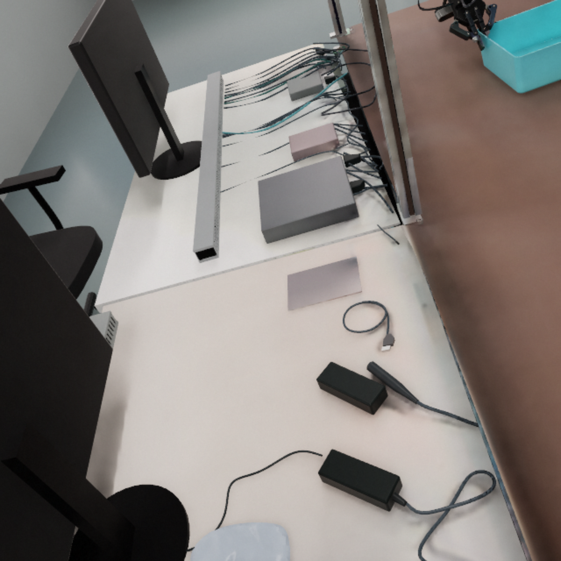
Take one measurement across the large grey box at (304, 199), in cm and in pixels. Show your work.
True size ≈ 21.7 cm
Edge pixels: (260, 213), (350, 186)
Size in pixels = √((350 - 260)² + (213 - 186)²) = 94 px
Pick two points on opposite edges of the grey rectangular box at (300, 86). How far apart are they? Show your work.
True size ≈ 11.0 cm
Edge pixels: (288, 91), (321, 80)
Size in pixels = √((321 - 288)² + (91 - 80)²) = 35 px
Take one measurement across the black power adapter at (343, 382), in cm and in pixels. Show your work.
True size ≈ 11.5 cm
Edge pixels: (321, 371), (382, 402)
Size in pixels = √((382 - 321)² + (402 - 371)²) = 68 px
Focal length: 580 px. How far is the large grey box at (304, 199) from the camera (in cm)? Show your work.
Distance from the camera = focal length · true size / size in pixels = 580 · 21.7 / 94 = 133.9 cm
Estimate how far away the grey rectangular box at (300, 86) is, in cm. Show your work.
Distance from the camera = focal length · true size / size in pixels = 580 · 11.0 / 35 = 182.3 cm
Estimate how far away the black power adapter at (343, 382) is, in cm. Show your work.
Distance from the camera = focal length · true size / size in pixels = 580 · 11.5 / 68 = 98.1 cm
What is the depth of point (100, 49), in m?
1.37
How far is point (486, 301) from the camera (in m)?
1.00
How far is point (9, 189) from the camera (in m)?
2.17
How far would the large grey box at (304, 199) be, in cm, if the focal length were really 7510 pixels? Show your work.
Distance from the camera = focal length · true size / size in pixels = 7510 · 21.7 / 94 = 1733.7 cm
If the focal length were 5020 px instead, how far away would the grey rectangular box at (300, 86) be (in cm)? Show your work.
Distance from the camera = focal length · true size / size in pixels = 5020 · 11.0 / 35 = 1577.7 cm
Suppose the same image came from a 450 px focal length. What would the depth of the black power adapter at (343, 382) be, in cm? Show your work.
Distance from the camera = focal length · true size / size in pixels = 450 · 11.5 / 68 = 76.1 cm
